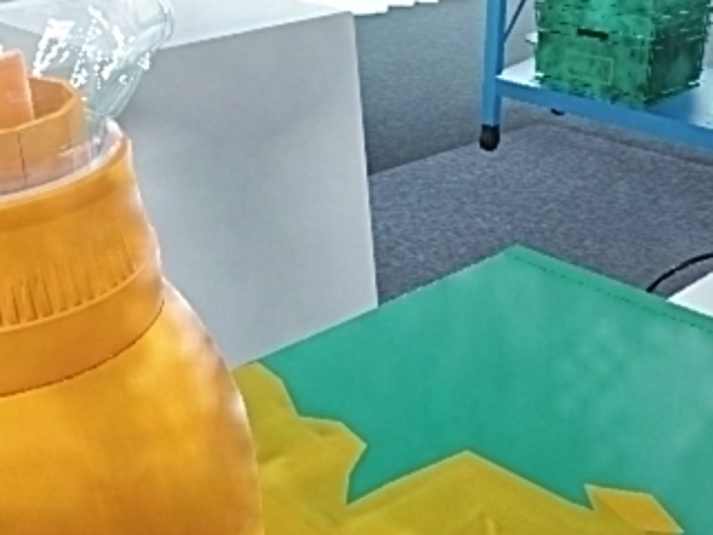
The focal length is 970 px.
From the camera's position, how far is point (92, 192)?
5.45 inches

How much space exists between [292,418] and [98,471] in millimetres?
422

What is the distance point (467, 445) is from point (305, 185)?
1141 millimetres

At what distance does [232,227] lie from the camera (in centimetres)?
157.2

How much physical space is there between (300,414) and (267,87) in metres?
1.047

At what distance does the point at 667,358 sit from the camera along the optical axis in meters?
0.628

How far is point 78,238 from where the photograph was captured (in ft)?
0.453

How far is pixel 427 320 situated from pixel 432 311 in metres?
0.013

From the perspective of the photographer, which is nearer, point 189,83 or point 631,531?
point 631,531

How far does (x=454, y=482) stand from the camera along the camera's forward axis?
0.511 m

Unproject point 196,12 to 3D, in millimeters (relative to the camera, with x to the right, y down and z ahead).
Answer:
(-278, -442, 1632)

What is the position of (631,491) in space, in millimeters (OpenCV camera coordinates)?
(135, 111, 510)

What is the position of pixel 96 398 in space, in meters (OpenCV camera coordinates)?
(-0.039, 0.020, 0.142)

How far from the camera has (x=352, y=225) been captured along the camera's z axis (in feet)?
5.748

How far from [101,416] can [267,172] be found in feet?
4.787

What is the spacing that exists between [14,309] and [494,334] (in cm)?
53.9

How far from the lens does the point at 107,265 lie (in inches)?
5.62

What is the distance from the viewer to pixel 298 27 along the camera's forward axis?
5.056 feet

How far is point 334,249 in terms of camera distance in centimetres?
174.1
